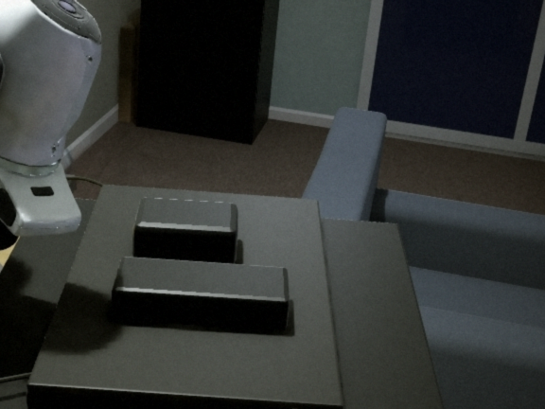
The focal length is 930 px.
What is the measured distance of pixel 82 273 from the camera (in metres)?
0.910

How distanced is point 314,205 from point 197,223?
207 millimetres

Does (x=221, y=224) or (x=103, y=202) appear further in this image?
(x=103, y=202)

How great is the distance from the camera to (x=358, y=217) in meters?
2.140

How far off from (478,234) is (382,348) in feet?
6.019

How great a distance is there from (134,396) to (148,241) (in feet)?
0.683

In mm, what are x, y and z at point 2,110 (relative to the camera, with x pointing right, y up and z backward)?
(-222, 77, -759)

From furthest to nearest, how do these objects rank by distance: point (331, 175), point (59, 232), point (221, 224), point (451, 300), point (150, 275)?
point (451, 300) → point (331, 175) → point (221, 224) → point (150, 275) → point (59, 232)

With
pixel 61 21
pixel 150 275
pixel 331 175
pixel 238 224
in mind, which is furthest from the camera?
pixel 331 175

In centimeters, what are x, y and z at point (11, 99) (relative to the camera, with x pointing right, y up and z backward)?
(-21.2, 8.5, -75.3)

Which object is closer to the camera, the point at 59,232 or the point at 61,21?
the point at 61,21

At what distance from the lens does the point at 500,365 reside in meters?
2.060

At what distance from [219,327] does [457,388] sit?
4.518 ft

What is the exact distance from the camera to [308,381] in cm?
78.2

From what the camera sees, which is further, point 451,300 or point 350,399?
point 451,300

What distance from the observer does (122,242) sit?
97.2 centimetres

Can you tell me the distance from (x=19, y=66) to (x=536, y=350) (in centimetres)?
158.8

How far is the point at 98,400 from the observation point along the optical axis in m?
0.753

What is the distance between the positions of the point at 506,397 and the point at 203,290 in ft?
4.679

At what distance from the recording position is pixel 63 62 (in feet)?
2.443

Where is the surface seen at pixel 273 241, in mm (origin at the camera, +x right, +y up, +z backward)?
(2, -40, -1002)

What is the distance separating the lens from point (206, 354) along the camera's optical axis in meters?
0.804

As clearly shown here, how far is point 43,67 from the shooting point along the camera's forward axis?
0.741m
